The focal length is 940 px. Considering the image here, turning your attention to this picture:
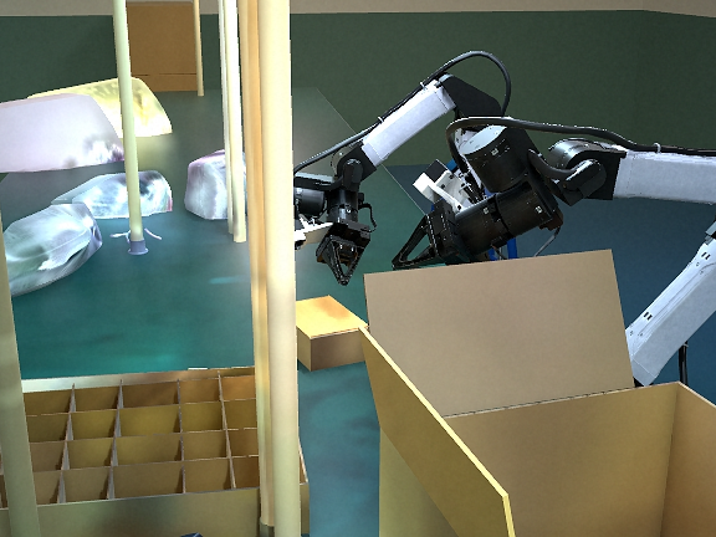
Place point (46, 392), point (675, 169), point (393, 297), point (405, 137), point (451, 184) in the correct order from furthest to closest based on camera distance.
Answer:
point (405, 137) > point (46, 392) > point (451, 184) > point (675, 169) > point (393, 297)

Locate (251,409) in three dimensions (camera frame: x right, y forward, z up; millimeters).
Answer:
(-150, 1330, -199)

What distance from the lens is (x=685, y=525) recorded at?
103.0 cm

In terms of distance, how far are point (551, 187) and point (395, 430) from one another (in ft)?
1.308

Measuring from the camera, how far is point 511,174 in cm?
106.3

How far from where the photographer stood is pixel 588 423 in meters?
0.998

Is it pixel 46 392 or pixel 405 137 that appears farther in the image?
pixel 405 137

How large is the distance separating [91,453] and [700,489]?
2.437ft

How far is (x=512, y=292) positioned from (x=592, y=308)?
94mm

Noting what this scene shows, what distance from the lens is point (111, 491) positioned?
3.668 ft

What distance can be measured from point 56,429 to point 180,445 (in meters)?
0.188

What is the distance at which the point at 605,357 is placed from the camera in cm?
100.8

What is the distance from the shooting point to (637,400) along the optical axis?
1.009 metres

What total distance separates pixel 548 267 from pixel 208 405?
0.547 metres

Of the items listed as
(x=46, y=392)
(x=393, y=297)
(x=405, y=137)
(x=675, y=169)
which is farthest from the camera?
(x=405, y=137)

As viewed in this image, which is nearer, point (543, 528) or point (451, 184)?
point (543, 528)

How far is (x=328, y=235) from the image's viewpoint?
1.649 metres

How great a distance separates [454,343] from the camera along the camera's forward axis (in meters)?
0.968

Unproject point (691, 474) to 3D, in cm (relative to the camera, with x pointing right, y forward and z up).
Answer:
(36.0, 101.0, -22.2)

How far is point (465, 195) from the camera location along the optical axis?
3.807ft

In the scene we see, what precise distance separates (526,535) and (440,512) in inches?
10.80

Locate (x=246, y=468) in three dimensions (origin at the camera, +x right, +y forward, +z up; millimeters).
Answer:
(-138, 1173, -248)
